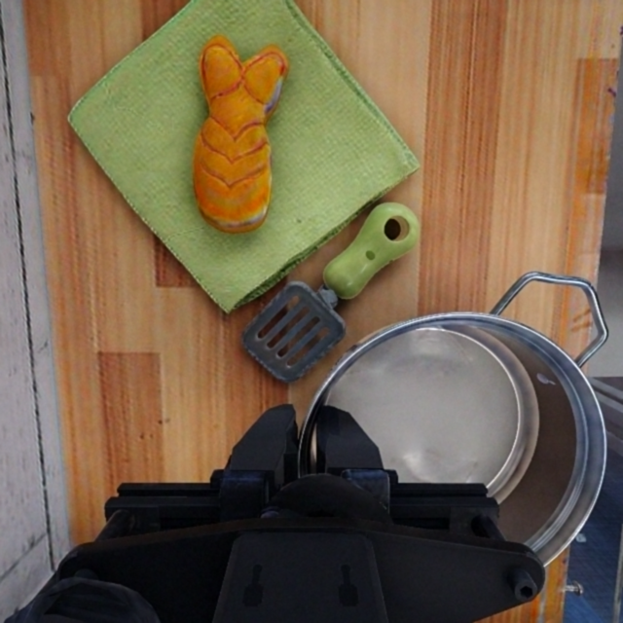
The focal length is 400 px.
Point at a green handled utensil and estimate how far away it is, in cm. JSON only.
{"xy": [364, 254], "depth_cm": 16.5}
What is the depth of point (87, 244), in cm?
18.1
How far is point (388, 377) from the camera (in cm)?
15.7
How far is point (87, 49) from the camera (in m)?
0.169
